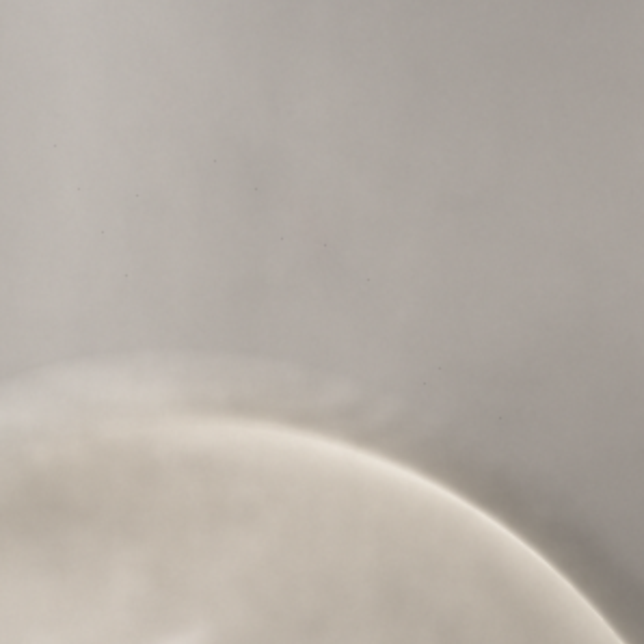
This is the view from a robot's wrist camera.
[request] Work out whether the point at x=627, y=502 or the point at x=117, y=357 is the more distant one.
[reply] the point at x=117, y=357
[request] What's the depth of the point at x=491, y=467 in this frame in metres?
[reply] 0.148m
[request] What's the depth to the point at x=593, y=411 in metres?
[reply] 0.145m
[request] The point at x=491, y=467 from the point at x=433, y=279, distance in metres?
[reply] 0.027m
